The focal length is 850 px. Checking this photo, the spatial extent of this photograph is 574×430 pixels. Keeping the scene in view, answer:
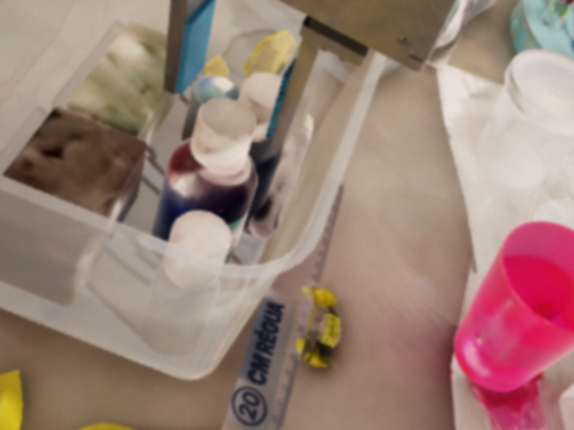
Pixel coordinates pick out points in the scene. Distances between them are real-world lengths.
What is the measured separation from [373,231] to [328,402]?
4.70 inches

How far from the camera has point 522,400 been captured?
46.8 centimetres

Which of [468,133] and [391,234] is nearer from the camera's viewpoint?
[391,234]

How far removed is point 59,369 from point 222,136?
0.449ft

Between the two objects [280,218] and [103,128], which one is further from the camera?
[280,218]

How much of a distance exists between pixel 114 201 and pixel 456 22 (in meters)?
0.296

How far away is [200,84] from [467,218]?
0.191m

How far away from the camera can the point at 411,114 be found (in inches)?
23.32

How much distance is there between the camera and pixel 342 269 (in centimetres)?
49.5

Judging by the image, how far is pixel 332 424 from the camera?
0.434 meters

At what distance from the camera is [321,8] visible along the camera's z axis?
296 mm

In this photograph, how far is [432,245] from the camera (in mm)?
523

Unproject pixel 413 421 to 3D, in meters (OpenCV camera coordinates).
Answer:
(0.066, 0.107, 0.446)

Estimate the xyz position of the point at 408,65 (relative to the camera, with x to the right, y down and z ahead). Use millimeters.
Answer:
(43, -53, 297)

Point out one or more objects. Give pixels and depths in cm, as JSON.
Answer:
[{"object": "pink plastic cup", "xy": [544, 269], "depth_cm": 45.2}]

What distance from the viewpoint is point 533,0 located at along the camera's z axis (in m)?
0.680

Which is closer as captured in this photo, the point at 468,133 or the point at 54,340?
the point at 54,340

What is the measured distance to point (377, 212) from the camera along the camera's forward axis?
52.8 cm
